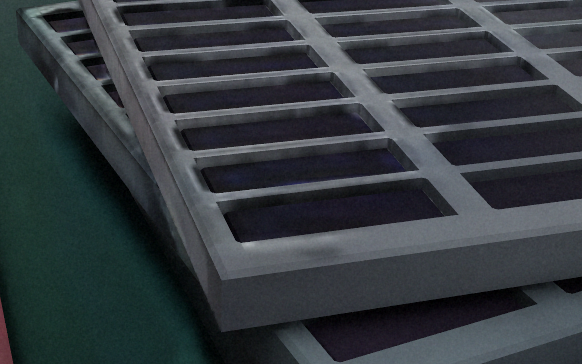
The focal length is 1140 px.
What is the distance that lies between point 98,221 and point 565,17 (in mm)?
231

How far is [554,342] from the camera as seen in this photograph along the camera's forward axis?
1.080ft

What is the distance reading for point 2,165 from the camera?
538 millimetres

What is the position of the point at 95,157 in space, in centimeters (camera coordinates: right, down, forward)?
(-9.4, -1.2, 54.8)

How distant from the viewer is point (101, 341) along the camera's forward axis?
42.0cm

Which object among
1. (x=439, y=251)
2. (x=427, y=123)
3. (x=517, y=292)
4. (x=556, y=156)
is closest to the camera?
(x=439, y=251)

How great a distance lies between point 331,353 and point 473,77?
0.171 metres

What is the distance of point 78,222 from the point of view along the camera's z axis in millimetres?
494

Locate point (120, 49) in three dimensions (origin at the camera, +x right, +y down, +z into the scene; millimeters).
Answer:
(-68, -53, 453)

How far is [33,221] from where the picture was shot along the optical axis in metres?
0.493

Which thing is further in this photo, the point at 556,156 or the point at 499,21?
the point at 499,21

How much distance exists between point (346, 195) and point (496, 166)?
0.177 feet

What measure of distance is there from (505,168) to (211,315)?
0.397 feet

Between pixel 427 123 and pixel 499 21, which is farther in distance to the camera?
pixel 499 21

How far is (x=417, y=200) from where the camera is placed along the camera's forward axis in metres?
0.358

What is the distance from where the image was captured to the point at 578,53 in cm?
47.9

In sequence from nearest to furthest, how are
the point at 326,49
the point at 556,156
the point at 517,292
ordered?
1. the point at 517,292
2. the point at 556,156
3. the point at 326,49

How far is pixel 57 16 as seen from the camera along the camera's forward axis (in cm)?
54.9

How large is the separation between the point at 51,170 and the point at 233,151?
184mm

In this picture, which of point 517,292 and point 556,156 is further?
point 556,156

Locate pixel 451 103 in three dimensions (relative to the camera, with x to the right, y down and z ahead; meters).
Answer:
(0.060, -0.029, 0.428)

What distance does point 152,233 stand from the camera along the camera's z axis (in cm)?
48.8

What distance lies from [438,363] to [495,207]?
2.53 inches
